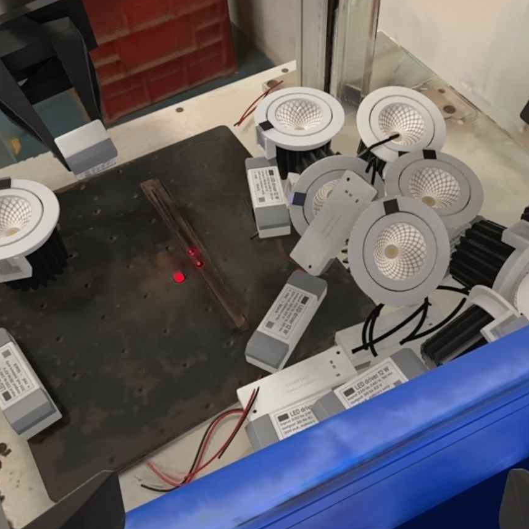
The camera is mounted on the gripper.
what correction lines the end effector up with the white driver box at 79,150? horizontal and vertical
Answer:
left by 14.4 cm, up by 1.7 cm
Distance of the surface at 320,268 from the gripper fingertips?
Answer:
38.5 cm
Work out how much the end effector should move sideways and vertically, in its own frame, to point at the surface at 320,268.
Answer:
right by 0.5 cm, down by 10.6 cm
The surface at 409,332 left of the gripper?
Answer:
nope
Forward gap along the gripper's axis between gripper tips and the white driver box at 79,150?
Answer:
26.4 cm
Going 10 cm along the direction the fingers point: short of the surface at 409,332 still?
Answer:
yep
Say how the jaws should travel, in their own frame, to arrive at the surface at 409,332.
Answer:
right by 7.9 cm, down by 14.1 cm, forward by 31.8 cm
